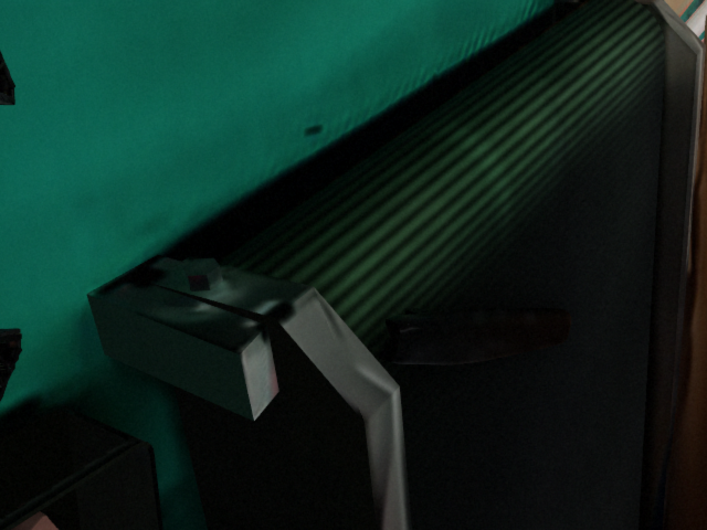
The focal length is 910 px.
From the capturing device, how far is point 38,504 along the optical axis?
0.982 feet

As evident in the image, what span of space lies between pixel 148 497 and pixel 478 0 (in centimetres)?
39.2

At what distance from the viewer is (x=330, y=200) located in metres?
0.41

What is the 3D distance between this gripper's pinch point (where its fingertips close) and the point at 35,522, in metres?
0.20

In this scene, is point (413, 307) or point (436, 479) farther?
point (436, 479)

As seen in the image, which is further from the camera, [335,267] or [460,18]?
[460,18]

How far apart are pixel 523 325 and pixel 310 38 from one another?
0.18m

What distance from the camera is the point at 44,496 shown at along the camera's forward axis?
0.30m

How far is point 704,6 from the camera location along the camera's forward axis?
1002 millimetres

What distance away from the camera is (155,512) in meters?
0.35

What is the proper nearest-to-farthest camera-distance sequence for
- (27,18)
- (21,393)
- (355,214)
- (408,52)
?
(27,18), (21,393), (355,214), (408,52)

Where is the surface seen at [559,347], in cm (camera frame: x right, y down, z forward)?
(13.5, 5.4, 59.4)

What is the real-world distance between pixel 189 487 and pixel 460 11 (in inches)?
13.14

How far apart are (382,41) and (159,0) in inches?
6.72

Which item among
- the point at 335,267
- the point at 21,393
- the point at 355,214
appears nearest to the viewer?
the point at 21,393

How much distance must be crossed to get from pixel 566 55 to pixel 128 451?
375mm

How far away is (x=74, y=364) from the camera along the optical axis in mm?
368

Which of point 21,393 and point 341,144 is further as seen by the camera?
point 341,144

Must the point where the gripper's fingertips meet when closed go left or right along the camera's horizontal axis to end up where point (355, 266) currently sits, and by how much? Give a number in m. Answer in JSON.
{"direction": "right", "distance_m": 0.082}

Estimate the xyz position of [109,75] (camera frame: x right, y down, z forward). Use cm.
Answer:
(-9.6, -7.4, 35.4)

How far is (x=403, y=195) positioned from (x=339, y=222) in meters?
0.04

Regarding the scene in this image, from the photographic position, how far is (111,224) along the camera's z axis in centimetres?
37.0

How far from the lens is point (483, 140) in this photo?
47.6 cm

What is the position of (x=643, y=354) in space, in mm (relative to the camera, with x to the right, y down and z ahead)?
(247, 77, 776)

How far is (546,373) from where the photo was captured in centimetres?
58.3

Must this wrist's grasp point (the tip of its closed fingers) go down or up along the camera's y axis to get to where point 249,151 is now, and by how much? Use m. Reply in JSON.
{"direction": "up", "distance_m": 0.044}

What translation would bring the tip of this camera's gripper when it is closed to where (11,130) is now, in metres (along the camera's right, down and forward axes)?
(-0.041, -0.038, 0.136)
